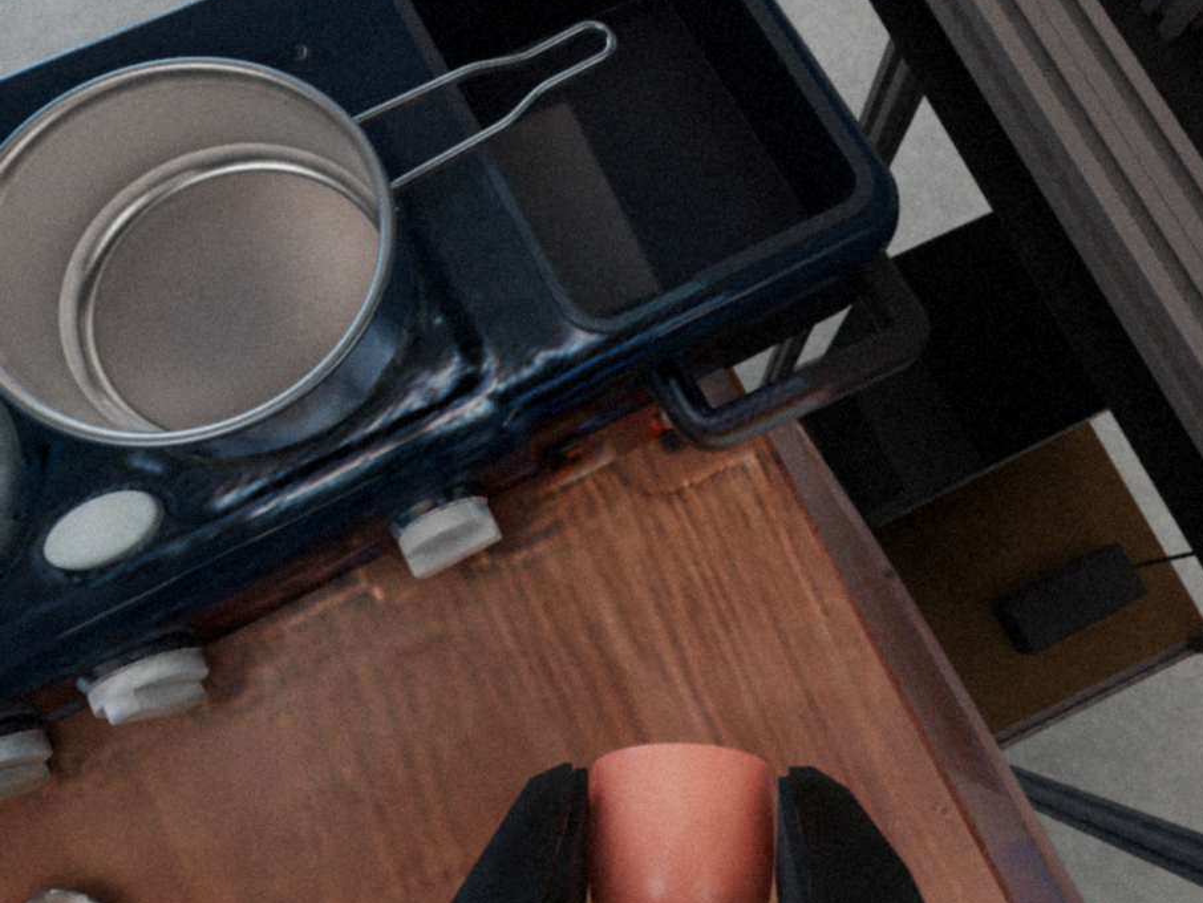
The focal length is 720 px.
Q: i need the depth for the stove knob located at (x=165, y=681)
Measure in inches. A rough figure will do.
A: About 8 inches
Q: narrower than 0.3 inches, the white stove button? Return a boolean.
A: False
